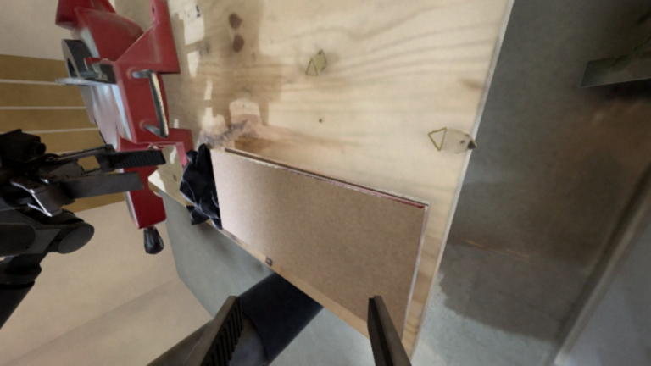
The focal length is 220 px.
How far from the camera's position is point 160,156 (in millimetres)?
315

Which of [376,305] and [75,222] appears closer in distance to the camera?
[376,305]

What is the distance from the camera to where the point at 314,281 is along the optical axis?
24.4 centimetres

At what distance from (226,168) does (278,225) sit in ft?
0.376

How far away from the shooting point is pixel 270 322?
1.730 ft

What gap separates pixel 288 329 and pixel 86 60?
639mm

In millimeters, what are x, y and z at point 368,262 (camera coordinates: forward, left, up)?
(190, -36, -67)

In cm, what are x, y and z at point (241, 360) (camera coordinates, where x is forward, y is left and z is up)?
(47.1, 17.8, -37.4)

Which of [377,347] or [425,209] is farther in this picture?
[425,209]

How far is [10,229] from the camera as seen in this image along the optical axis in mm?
386

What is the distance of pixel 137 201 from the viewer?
54.3cm

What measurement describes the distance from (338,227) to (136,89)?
39.9 cm

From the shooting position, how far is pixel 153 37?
1.175ft

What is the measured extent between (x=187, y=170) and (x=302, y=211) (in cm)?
27.7

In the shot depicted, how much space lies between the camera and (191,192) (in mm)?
400

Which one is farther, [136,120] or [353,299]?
[136,120]

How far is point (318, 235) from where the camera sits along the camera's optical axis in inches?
8.70
